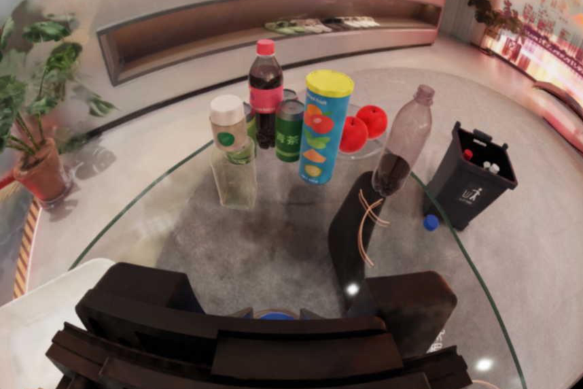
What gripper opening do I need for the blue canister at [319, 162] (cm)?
Around 6.4 cm across.

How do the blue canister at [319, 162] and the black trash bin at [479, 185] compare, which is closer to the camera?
I'd say the blue canister.

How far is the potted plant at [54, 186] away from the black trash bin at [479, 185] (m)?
I'd say 1.662 m.

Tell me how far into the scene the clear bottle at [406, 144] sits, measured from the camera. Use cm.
35.4 cm.

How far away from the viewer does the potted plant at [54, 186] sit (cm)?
I'd estimate 80.8 cm.

